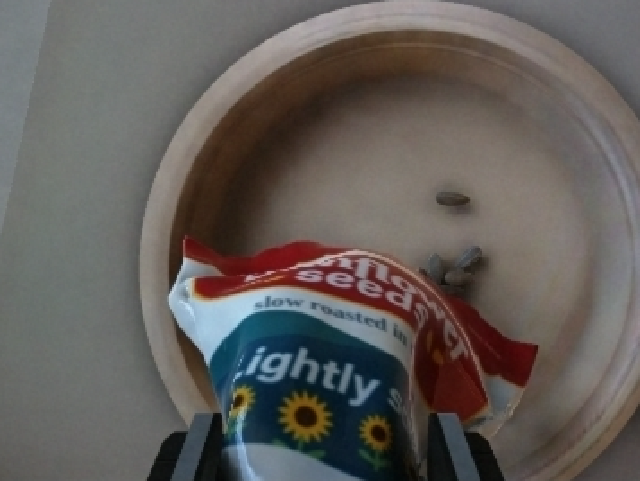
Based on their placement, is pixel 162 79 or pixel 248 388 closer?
pixel 248 388

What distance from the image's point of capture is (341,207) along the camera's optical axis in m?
0.338

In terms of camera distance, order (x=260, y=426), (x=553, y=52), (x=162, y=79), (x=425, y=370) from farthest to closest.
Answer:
(x=162, y=79) → (x=553, y=52) → (x=425, y=370) → (x=260, y=426)

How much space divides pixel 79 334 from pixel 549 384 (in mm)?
209

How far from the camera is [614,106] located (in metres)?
0.314

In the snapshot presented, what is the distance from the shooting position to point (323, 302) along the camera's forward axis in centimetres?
22.6

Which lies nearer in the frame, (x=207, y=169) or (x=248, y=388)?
(x=248, y=388)

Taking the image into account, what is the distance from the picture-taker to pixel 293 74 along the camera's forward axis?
0.321 m

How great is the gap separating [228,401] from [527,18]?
0.220 m

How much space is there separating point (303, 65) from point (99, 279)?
128mm

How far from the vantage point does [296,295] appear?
226mm

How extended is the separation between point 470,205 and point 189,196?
0.395 feet

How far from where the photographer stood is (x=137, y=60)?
33.7cm

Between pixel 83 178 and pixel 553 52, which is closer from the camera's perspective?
pixel 553 52

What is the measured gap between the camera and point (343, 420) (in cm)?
19.5

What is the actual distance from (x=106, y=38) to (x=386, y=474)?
23.2 cm

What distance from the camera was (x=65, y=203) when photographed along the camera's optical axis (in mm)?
340

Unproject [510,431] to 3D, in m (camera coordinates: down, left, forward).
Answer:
(0.084, -0.084, 0.343)

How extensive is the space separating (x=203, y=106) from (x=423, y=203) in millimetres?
102

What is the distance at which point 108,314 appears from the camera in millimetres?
343

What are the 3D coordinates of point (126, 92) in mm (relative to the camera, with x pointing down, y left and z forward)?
(-64, 83, 338)

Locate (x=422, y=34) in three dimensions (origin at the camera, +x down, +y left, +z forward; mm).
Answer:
(-83, -41, 316)

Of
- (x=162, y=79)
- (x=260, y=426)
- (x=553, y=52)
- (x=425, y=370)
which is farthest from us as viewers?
(x=162, y=79)
